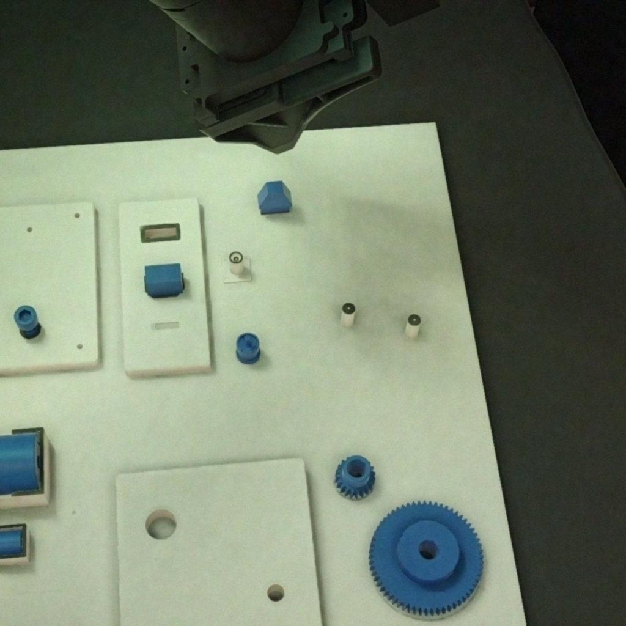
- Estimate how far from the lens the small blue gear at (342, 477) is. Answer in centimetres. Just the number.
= 68.5
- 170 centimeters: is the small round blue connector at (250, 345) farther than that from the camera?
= no
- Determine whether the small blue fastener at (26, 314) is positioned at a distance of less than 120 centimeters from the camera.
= yes
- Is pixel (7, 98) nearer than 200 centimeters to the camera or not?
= yes
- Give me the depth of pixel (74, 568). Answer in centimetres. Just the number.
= 66.7
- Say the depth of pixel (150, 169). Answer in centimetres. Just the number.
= 78.6
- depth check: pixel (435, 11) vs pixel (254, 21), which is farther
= pixel (435, 11)
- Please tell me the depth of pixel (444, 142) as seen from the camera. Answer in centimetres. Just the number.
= 81.3
